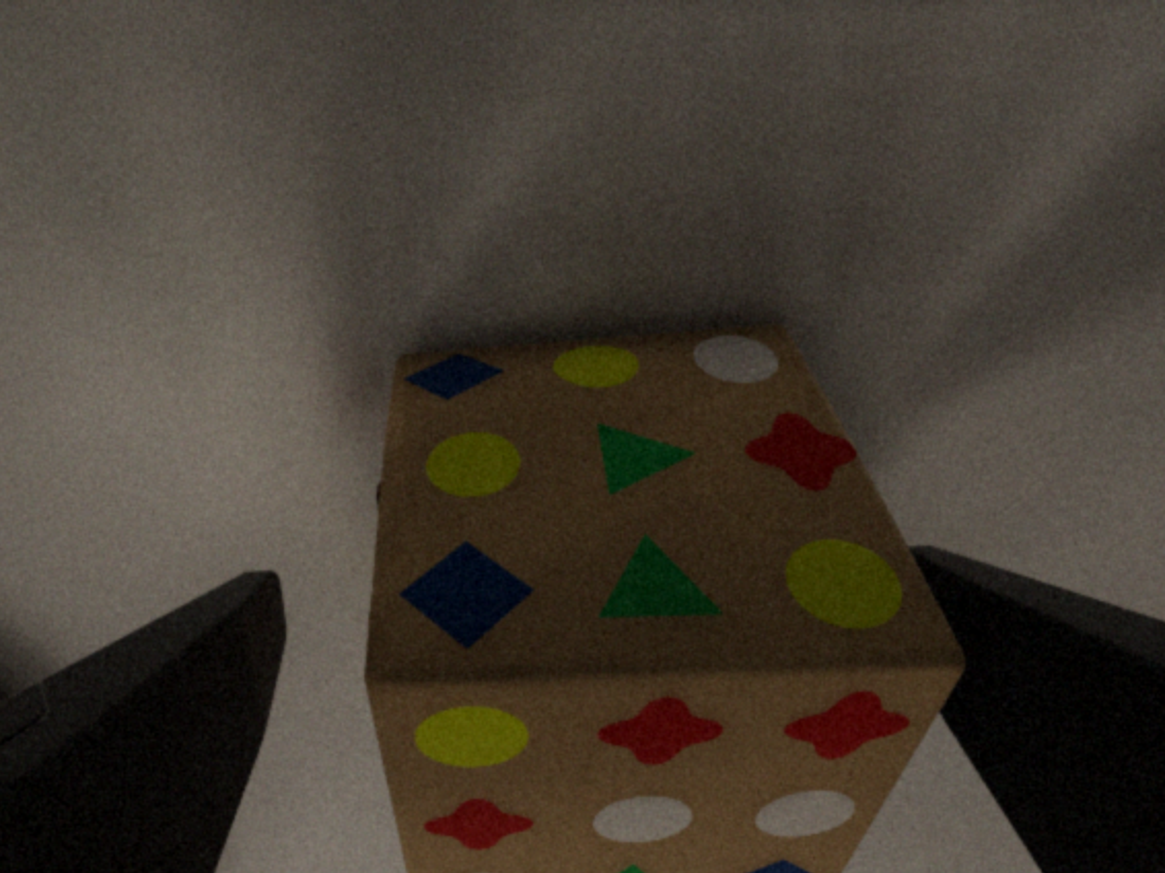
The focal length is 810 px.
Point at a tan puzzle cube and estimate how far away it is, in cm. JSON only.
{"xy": [540, 676], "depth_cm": 7.3}
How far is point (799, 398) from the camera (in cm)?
10.1
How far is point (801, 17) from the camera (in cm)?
8.9
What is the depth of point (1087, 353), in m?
0.12
